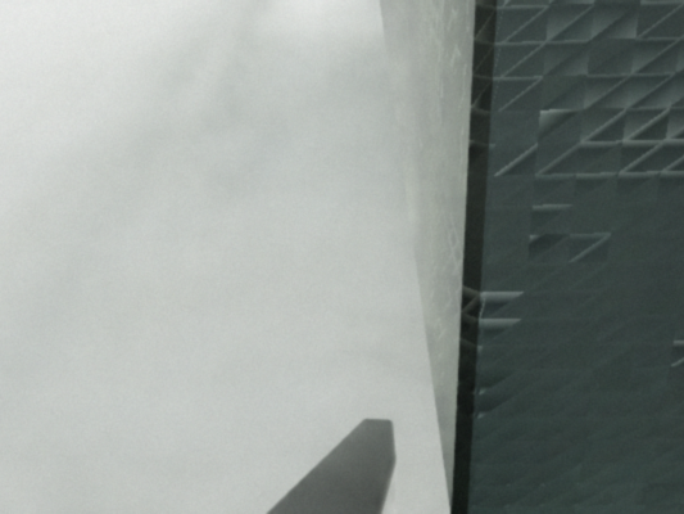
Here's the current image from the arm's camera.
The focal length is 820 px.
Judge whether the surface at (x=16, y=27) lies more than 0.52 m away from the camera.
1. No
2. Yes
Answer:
1
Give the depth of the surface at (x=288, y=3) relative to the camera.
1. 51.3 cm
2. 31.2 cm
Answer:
2
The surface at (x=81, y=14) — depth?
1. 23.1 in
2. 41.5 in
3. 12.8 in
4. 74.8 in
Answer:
3
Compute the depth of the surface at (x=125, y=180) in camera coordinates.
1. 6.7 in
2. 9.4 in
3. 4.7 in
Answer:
2
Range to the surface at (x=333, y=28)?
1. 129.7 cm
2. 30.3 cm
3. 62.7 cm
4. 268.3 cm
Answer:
2
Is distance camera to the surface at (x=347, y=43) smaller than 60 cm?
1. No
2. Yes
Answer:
2
